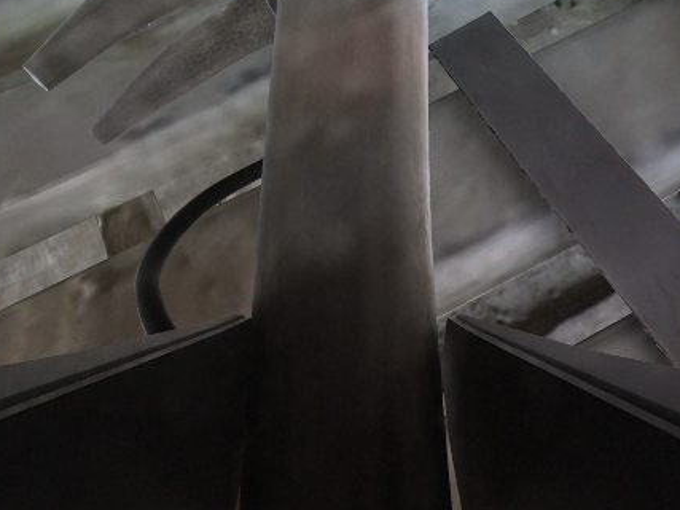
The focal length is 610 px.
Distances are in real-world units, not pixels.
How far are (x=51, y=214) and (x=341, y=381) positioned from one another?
0.199 meters

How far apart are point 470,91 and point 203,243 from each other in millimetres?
100

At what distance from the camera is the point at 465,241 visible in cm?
18.8

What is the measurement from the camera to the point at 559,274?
114.1 cm

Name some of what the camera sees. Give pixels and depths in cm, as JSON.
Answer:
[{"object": "black power cord", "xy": [155, 263], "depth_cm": 15.2}, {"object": "long flat strip", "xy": [550, 123], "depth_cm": 18.1}]

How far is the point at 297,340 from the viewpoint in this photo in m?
0.081

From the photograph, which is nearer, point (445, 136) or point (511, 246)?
point (511, 246)

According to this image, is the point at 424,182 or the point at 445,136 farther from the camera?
the point at 445,136

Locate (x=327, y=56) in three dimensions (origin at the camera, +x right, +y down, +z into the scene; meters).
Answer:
(-0.002, -0.034, 0.105)

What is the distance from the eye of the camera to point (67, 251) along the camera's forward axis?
1406mm

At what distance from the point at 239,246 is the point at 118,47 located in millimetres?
122

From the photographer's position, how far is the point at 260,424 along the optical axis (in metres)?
0.077

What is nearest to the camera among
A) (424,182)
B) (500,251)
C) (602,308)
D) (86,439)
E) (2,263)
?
(86,439)

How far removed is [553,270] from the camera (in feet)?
3.777

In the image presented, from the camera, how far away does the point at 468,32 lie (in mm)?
202

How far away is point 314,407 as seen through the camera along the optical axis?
0.076 m

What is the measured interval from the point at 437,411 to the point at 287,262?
2.9 cm

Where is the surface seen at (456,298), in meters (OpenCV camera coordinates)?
(0.037, 0.014, 0.194)
